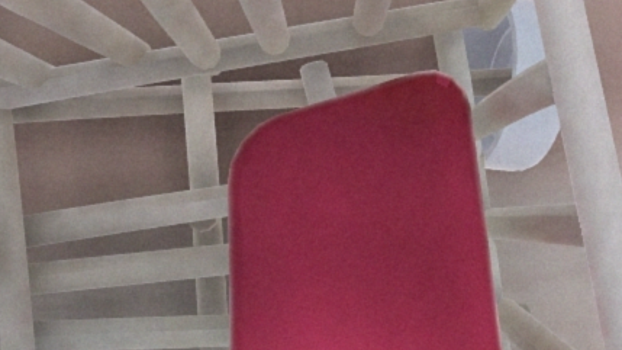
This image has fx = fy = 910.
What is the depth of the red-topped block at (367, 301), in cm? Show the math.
Actual size ≈ 3.0 cm
Edges: (229, 304), (495, 300)
Size in pixels = √((495 - 229)² + (304 - 300)²) = 266 px
Distance from the camera = focal length · actual size / size in pixels = 910 · 3.0 / 266 = 10.3 cm
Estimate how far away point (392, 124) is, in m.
0.105
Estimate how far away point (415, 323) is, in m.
0.102
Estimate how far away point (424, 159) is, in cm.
10.4
